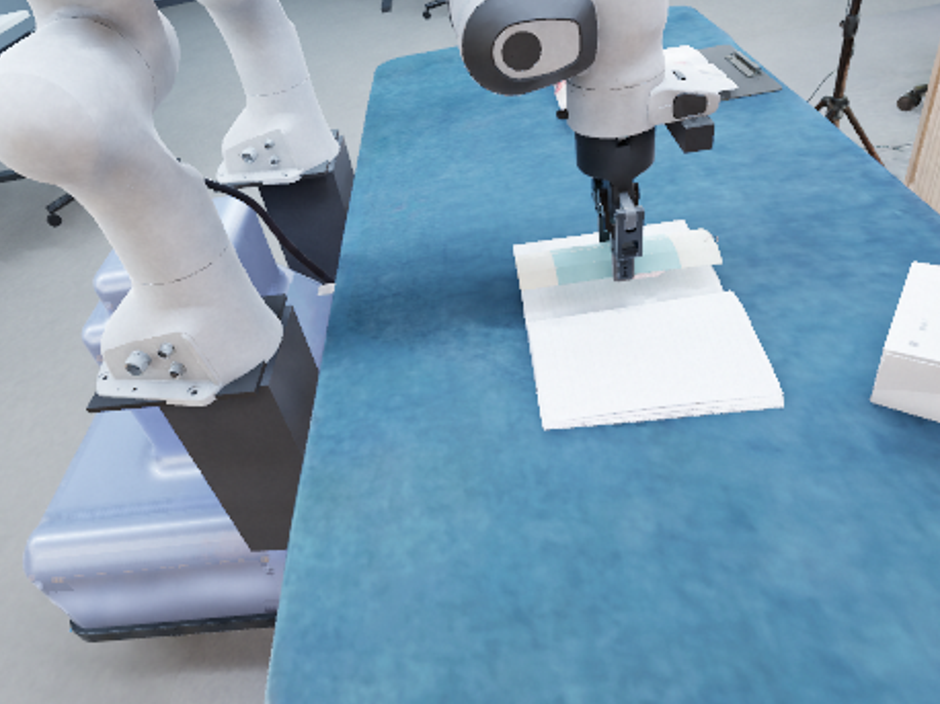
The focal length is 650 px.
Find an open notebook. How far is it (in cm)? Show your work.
Position in the image: (651, 341)
Edge pixels: (533, 364), (754, 334)
Size in pixels = √((754 − 533)² + (364 − 334)²) = 223 px
True size ≈ 21.1 cm
Depth = focal length × true size ÷ size in pixels = 650 × 21.1 ÷ 223 = 61.5 cm
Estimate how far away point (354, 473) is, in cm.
60.7
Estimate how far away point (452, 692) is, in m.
0.446
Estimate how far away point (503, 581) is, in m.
0.500
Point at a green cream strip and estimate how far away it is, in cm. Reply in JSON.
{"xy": [540, 263], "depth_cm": 72.5}
